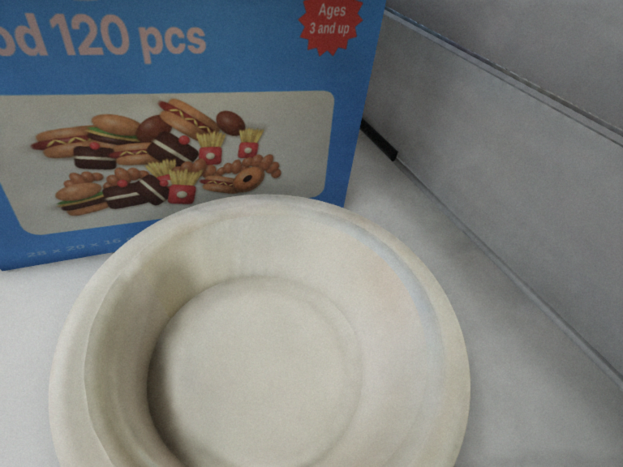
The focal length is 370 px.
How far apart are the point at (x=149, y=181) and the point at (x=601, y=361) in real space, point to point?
Around 0.254 m, point to point.
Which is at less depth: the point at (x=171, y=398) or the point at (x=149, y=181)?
The nearer one is the point at (x=171, y=398).
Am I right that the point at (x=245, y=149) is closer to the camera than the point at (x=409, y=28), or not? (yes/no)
yes
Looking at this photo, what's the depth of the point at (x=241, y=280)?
It's roughly 0.201 m from the lens.
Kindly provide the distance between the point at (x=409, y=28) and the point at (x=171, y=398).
About 0.279 m apart.
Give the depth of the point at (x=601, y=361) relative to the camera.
0.193 m.
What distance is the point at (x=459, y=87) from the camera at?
0.237 m or so.
